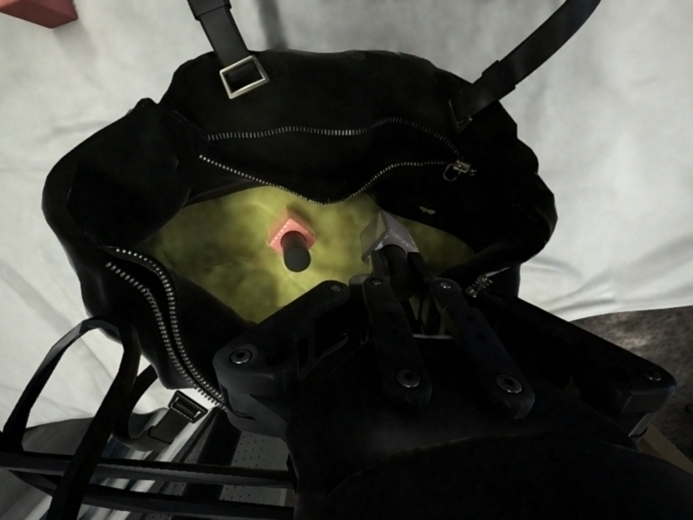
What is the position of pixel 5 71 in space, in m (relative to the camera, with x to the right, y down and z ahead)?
(-0.279, -0.153, 0.229)

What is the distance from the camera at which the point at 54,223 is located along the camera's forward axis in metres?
0.118

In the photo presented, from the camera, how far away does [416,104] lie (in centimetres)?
19.5

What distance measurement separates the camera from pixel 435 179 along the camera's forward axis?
0.225 metres

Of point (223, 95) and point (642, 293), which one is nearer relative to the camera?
point (223, 95)

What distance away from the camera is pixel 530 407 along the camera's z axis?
0.072 meters

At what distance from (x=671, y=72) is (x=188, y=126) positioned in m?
0.352

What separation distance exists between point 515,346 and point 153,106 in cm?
19.4

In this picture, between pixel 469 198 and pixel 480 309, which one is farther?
pixel 469 198

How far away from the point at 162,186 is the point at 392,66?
146 mm

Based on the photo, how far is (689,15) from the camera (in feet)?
0.725

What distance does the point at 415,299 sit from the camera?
148 mm

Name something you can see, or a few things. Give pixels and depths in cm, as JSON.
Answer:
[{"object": "black bag", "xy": [378, 116], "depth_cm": 20.2}, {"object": "salmon nail polish bottle", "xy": [279, 226], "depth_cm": 21.8}]

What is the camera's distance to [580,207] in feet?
0.923

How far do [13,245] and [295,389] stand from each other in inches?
15.58

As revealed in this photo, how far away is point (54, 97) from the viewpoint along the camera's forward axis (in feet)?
0.784

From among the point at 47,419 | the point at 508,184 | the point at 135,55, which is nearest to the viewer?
the point at 508,184

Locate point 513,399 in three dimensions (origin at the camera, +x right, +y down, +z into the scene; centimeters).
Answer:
(3.9, 3.3, 7.1)
